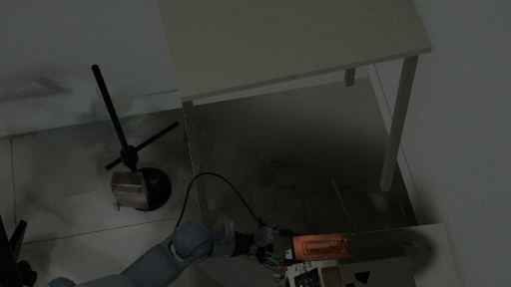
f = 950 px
* **the copper rectangular slab seen at <309, 243> size along longest axis (metres):** 0.15
